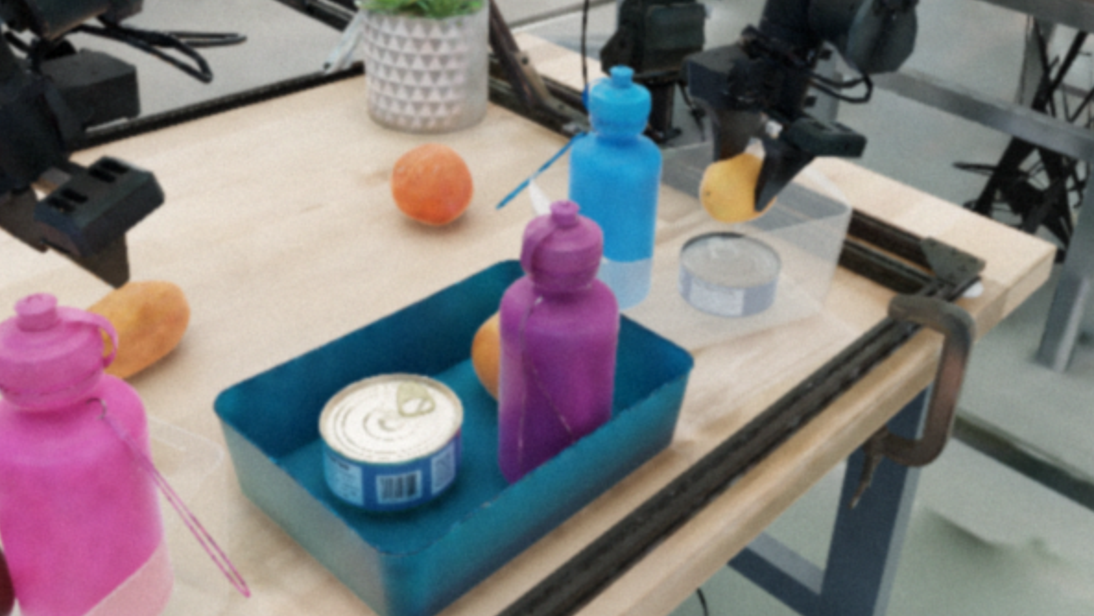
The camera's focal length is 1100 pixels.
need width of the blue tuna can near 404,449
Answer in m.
0.082
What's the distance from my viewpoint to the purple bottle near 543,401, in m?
0.656
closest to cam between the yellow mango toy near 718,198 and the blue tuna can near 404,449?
blue tuna can
